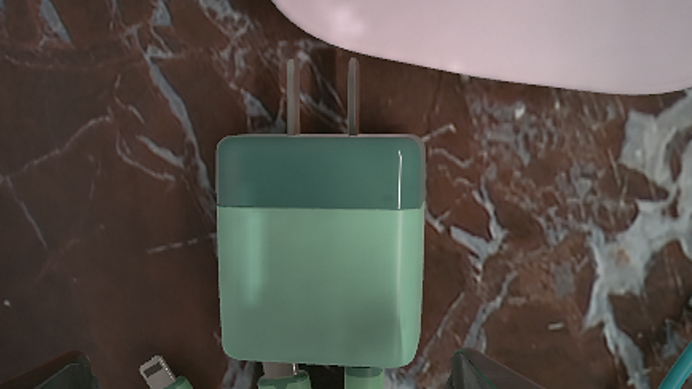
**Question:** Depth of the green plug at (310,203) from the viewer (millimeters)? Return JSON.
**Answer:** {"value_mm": 166}

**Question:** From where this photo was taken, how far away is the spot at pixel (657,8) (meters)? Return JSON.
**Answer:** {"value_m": 0.149}

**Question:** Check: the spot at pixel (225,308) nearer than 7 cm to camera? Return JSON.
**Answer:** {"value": false}

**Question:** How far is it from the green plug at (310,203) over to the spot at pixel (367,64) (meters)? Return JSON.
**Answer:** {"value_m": 0.039}

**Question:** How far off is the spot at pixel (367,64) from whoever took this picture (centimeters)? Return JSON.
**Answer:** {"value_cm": 18.8}

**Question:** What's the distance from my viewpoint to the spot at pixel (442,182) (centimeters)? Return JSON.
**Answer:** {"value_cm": 19.0}

